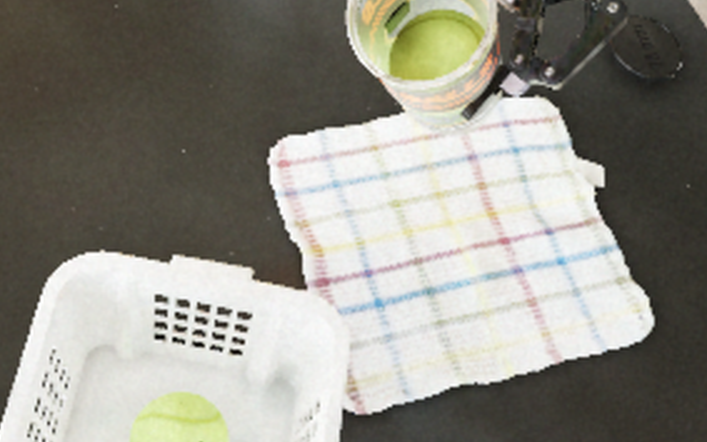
(1) Estimate depth: the point at x=341, y=73.
Solution: 75.5 cm
(2) Going by depth from the camera, is the white checkered cloth @ x=480, y=305 the nearer one relative to the point at x=595, y=61? Write 1 for yes and 0 for no.
Solution: 1
(3) the point at x=176, y=280 further from lens than the black round lid @ x=650, y=46
Write 1 for yes and 0 for no.
Solution: 0
(4) Is the point at x=13, y=230 at a shallower depth than the point at x=333, y=3? Write 1 for yes and 0 for no.
Solution: 1
